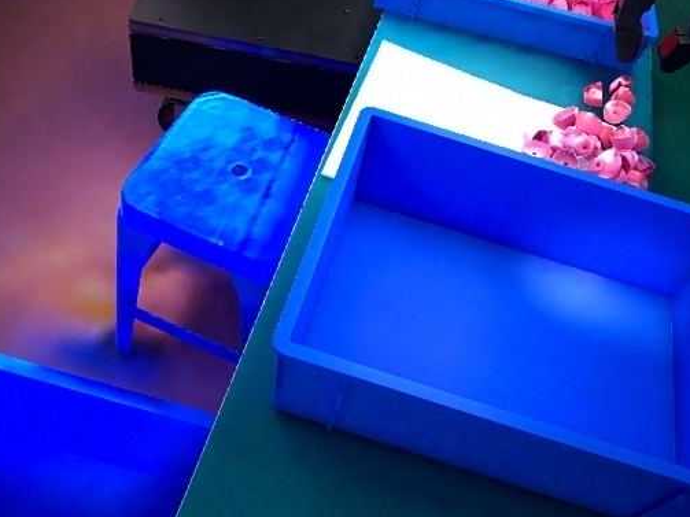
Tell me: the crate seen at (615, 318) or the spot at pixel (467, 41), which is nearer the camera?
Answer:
Weighing the crate seen at (615, 318) against the spot at pixel (467, 41) for camera distance, the nearer is the crate seen at (615, 318).
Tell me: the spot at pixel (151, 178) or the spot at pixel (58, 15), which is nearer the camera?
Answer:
Weighing the spot at pixel (151, 178) against the spot at pixel (58, 15) for camera distance, the nearer is the spot at pixel (151, 178).
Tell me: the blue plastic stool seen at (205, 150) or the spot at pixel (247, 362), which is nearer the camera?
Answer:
Weighing the blue plastic stool seen at (205, 150) against the spot at pixel (247, 362) for camera distance, the nearer is the spot at pixel (247, 362).
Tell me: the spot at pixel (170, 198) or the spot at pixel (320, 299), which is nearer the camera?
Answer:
Weighing the spot at pixel (170, 198) against the spot at pixel (320, 299) for camera distance, the nearer is the spot at pixel (320, 299).
